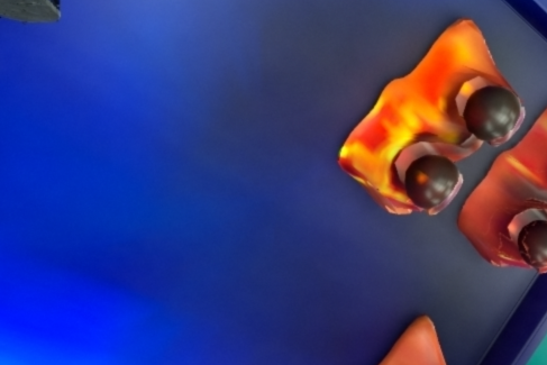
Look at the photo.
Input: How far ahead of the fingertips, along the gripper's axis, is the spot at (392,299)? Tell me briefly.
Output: I'd say 0.143 m.
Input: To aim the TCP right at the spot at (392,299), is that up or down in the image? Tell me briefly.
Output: The answer is down.
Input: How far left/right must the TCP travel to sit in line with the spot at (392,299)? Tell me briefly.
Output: For the spot at (392,299): 0.076 m right.
